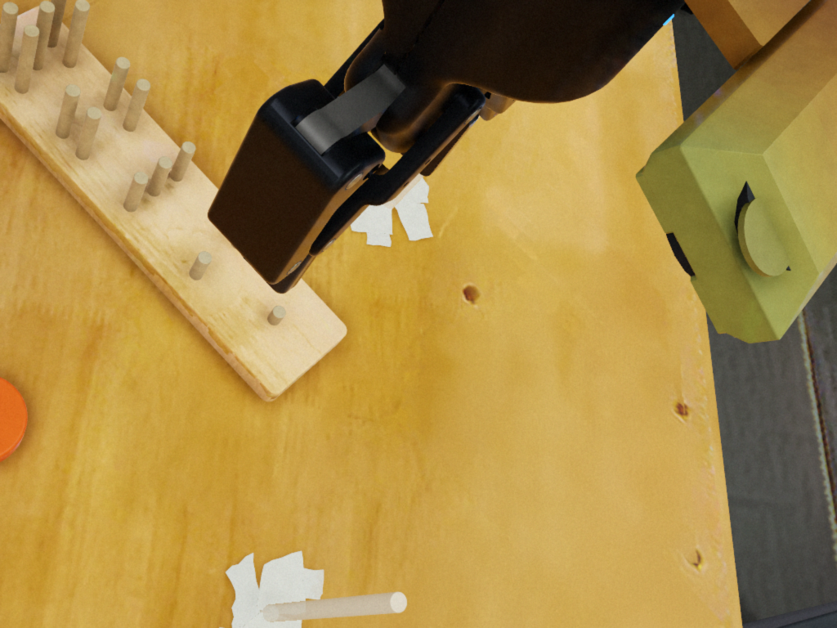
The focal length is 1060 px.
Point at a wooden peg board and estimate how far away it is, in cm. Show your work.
Position in the image: (123, 164)
Edge pixels: (2, 8), (298, 379)
Size in pixels = √((298 − 2)² + (379 − 8)²) = 475 px
Actual size ≈ 20.0 cm
Distance from the camera = focal length × actual size ÷ size in pixels = 1060 × 20.0 ÷ 475 = 44.6 cm
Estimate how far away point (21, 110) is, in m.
0.472
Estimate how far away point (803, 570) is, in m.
1.447
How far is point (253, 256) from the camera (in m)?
0.288
